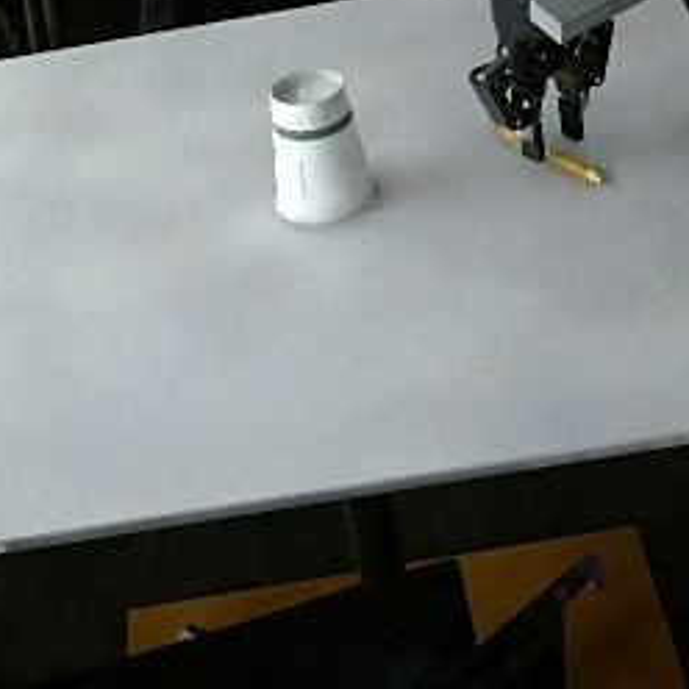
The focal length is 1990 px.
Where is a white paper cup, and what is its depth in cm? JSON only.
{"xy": [331, 143], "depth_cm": 164.7}
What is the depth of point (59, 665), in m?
2.327
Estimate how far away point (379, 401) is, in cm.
145.8
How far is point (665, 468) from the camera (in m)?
2.432
